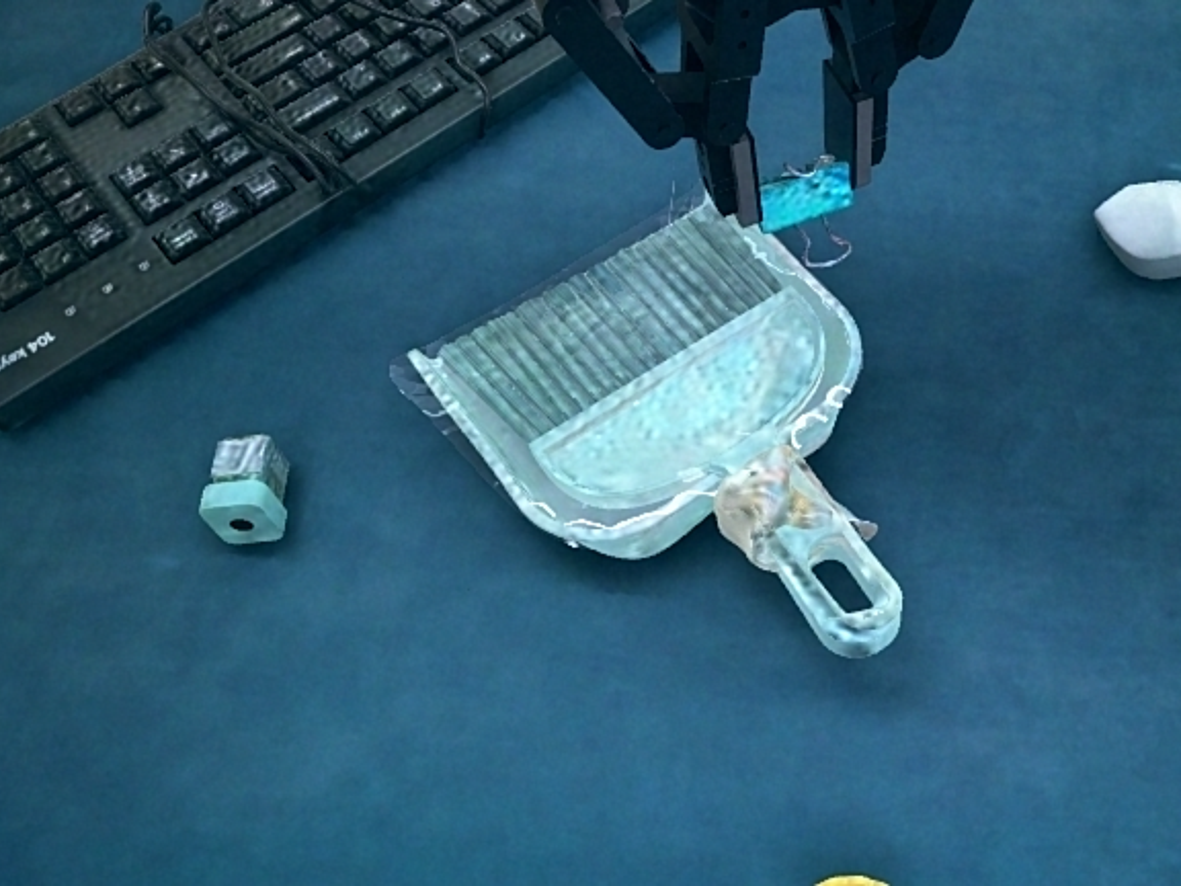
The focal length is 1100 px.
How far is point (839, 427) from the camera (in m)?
0.417
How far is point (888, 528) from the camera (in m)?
0.397
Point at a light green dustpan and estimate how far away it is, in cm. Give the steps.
Location: (568, 417)
Edges: (592, 549), (840, 301)
Size in the image = √((840 − 592)² + (549 − 301)²) = 351 px
Actual size ≈ 12.9 cm
Depth = focal length × actual size / size in the image = 1100 × 12.9 / 351 = 40.4 cm
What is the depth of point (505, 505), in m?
0.409
